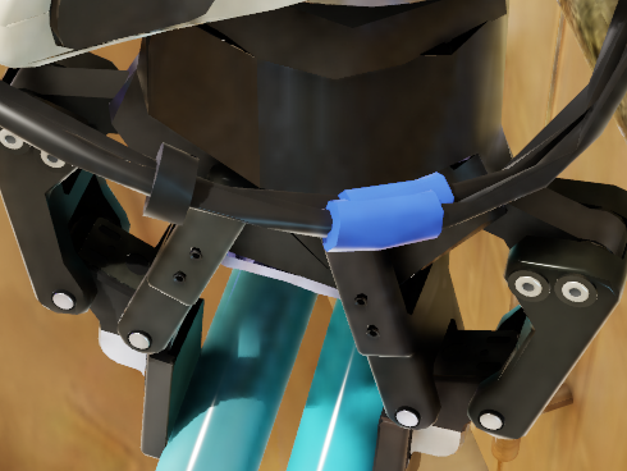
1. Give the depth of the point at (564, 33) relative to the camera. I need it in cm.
91.3
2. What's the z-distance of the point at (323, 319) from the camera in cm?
166.0
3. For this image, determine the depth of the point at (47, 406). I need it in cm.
163.4
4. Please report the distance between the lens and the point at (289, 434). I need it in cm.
162.5
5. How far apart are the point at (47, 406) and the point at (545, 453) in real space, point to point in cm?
55.3
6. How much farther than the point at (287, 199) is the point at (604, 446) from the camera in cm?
56.6
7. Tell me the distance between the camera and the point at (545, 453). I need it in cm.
114.2
